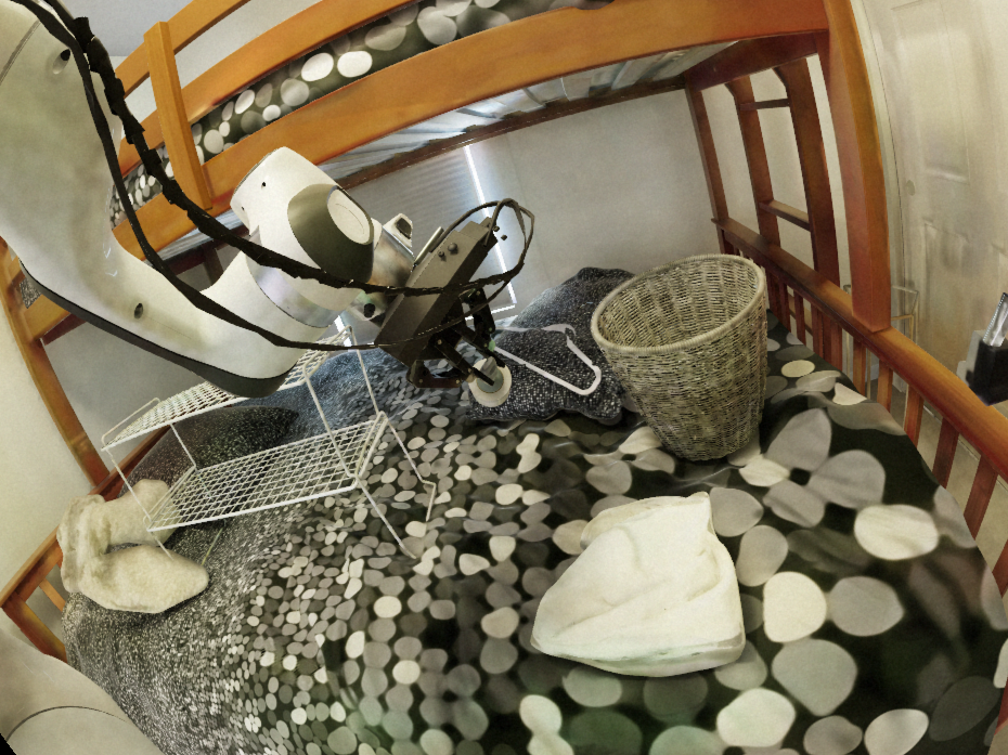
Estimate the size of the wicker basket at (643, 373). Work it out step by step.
Physical span ≈ 34.4 cm
Opposite edges: (679, 259), (679, 456)
Span in pixels = 456 − 259 = 197 px
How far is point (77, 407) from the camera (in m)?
1.003
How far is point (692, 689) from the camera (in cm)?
41.7
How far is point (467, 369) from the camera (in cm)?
53.8
